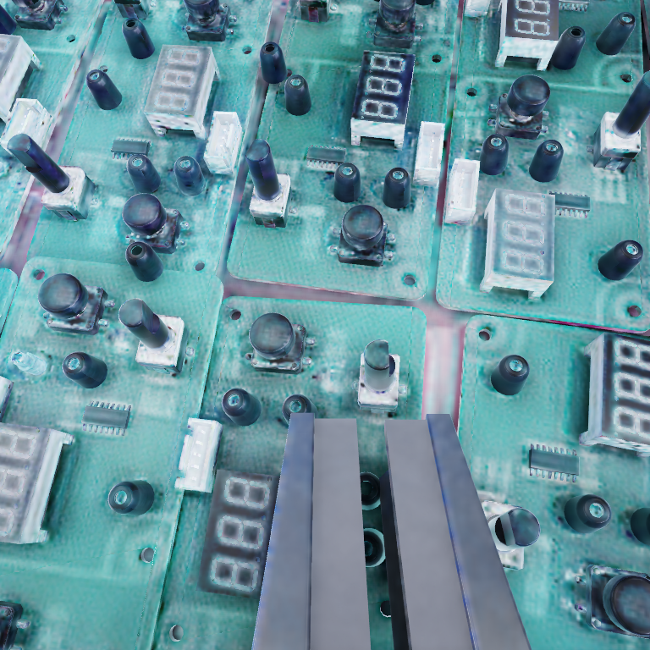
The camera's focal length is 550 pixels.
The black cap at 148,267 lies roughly 0.069 metres from the fingertips.
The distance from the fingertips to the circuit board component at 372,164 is 0.082 metres.
